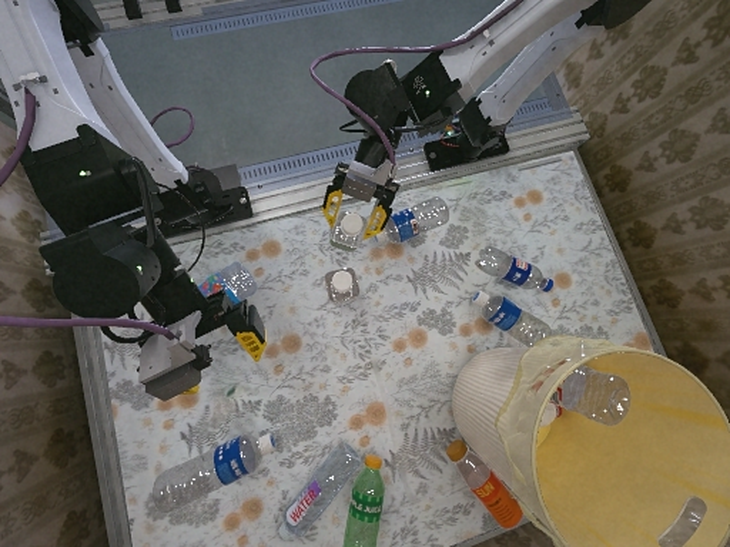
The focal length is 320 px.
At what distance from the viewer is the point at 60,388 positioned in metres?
0.588

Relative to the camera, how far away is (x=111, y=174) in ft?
0.945

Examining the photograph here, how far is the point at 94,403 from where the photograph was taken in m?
0.632

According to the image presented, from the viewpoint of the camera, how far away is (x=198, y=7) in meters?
0.759

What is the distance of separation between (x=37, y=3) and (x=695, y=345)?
117.1 centimetres

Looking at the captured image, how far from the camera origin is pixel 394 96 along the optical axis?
1.302ft

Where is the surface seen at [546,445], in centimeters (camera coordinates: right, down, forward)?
(36.2, 34.3, 63.3)

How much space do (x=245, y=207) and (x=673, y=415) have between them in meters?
0.793

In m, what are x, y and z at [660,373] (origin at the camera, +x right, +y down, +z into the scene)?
(0.390, 0.133, 0.419)

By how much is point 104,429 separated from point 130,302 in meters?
0.526

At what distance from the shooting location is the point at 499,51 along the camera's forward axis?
0.399 m

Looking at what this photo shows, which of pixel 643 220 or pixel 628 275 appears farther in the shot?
pixel 628 275

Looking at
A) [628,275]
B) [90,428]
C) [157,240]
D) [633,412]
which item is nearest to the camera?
[157,240]

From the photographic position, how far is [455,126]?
765 millimetres

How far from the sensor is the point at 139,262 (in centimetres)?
27.1

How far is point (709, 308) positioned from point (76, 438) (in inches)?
49.44

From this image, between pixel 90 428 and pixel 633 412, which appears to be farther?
pixel 90 428

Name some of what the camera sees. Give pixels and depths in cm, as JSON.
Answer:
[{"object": "green plastic bottle", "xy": [361, 509], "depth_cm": 54.8}]
